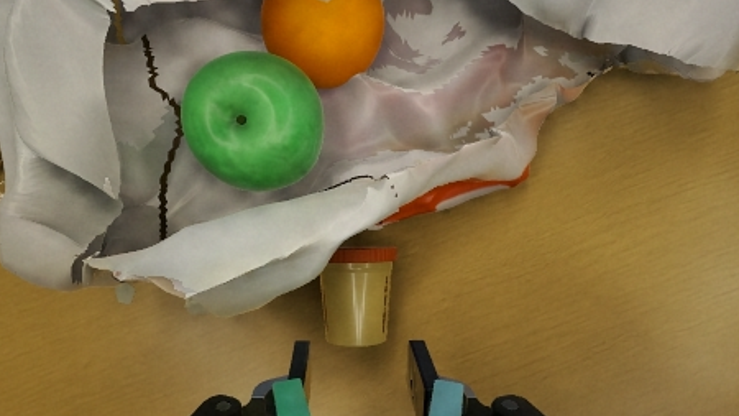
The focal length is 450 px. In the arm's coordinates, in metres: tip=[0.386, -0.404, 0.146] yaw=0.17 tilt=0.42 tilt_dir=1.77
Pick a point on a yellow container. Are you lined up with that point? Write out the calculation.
Yellow container: at (353, 286)
Where the gripper would land: (356, 346)
Gap right in the image ~ -0.001 m
Gap up in the image ~ 0.033 m
Image right, in the arm's axes = (cos(yaw), sin(yaw)) = (cos(0.17), sin(0.17)) = (0.986, 0.169)
Image up, in the arm's axes = (-sin(yaw), cos(yaw)) = (-0.169, 0.986)
Move = gap right * image right + gap up * image up = -0.001 * (0.986, 0.169) + 0.033 * (-0.169, 0.986) = (-0.007, 0.032) m
Goal = tip + move = (0.386, -0.404) + (-0.007, 0.032) = (0.379, -0.372) m
Distance to move = sqrt((-0.007)**2 + 0.032**2) = 0.033 m
Lined up (within 0.02 m)? 0.033 >= 0.02, so no
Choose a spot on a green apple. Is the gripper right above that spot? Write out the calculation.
Green apple: at (276, 120)
Where the gripper would land: (356, 346)
Gap right in the image ~ -0.041 m
Gap up in the image ~ 0.116 m
Image right, in the arm's axes = (cos(yaw), sin(yaw)) = (cos(0.17), sin(0.17)) = (0.986, 0.169)
Image up, in the arm's axes = (-sin(yaw), cos(yaw)) = (-0.169, 0.986)
Move = gap right * image right + gap up * image up = -0.041 * (0.986, 0.169) + 0.116 * (-0.169, 0.986) = (-0.060, 0.107) m
Goal = tip + move = (0.386, -0.404) + (-0.060, 0.107) = (0.326, -0.297) m
Distance to move = sqrt((-0.060)**2 + 0.107**2) = 0.123 m
Lined up (within 0.02 m)? 0.123 >= 0.02, so no
